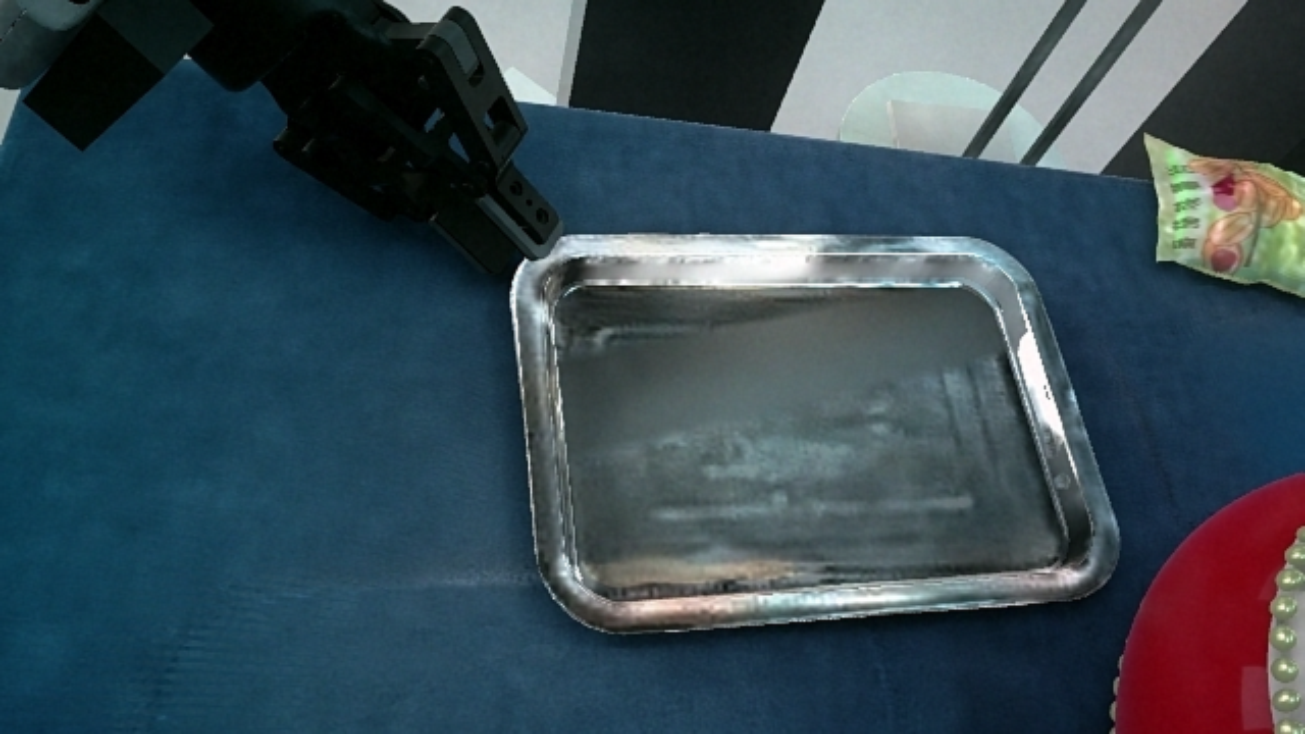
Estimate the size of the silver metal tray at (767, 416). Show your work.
Actual size: about 24.9 cm
Edge pixels: (526, 440), (1076, 398)
Apparent size = sqrt((1076 - 526)^2 + (440 - 398)^2) = 552 px
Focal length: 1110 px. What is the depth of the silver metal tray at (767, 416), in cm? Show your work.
Distance from the camera = focal length * actual size / apparent size = 1110 * 24.9 / 552 = 50.1 cm
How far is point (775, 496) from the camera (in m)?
0.47
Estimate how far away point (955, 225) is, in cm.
56.3
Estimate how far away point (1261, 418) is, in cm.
54.1
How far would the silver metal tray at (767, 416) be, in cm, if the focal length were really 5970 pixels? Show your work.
Distance from the camera = focal length * actual size / apparent size = 5970 * 24.9 / 552 = 269.3 cm
